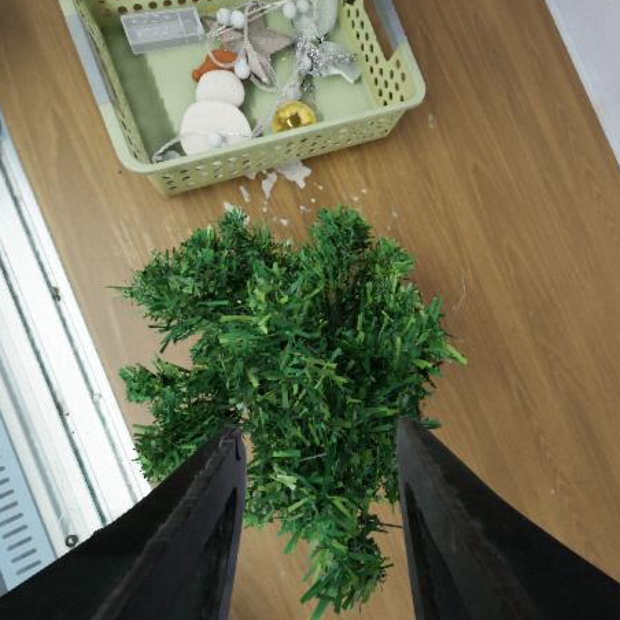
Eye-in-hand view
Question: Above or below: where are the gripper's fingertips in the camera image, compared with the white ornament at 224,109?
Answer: In the camera image, the gripper's fingertips are below the white ornament at 224,109.

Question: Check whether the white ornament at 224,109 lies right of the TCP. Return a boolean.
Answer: false

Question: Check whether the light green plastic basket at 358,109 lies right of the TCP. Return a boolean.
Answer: true

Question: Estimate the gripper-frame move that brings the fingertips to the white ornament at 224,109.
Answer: Shift 4.1 in left, 3.6 in up and 14.1 in forward.

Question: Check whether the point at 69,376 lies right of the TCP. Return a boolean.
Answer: false

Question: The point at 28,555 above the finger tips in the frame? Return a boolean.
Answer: False.

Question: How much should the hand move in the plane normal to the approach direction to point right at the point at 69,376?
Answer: The sideways and vertical offset from the gripper's axis to the point at 69,376 is 9.6 in left and 5.6 in down.

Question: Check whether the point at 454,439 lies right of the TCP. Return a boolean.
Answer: true

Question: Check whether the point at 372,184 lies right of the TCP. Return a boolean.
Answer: true

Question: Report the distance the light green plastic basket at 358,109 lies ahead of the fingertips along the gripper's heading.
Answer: 17.1 in along the approach axis.

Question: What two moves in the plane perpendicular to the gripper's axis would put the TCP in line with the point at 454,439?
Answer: The sideways and vertical offset from the gripper's axis to the point at 454,439 is 5.7 in right and 10.1 in down.

